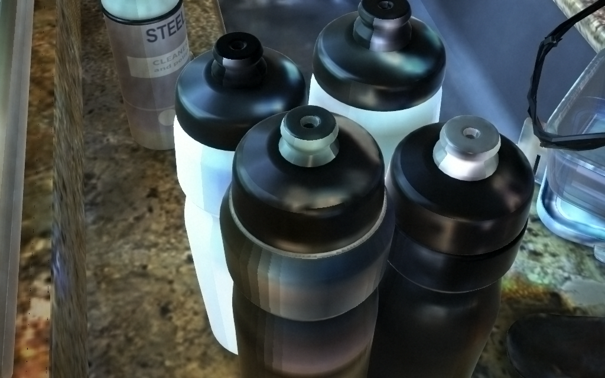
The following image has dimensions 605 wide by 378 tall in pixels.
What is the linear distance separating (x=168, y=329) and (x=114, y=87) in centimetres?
27.8

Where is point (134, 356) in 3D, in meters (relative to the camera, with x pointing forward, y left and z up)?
(0.479, 0.114, -0.114)

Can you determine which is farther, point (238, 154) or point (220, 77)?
point (220, 77)

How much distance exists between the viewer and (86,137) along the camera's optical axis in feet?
2.047

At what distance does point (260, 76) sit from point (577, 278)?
32.1 centimetres

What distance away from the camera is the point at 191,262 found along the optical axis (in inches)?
20.98

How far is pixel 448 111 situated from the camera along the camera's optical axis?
40.78 inches

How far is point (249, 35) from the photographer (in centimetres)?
33.2

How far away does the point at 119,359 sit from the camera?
47.7 cm

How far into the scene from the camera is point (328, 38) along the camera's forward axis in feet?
1.188

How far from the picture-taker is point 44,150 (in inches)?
18.60

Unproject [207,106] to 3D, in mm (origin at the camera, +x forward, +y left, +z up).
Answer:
(328, 44, 39)

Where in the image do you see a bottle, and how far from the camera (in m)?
[294, 293], 0.276 m

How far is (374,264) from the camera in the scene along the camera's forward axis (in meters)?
0.281

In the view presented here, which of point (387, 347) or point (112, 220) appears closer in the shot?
point (387, 347)

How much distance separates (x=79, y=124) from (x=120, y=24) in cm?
12.5

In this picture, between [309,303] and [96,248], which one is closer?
[309,303]

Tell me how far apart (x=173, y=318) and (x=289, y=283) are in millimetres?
250
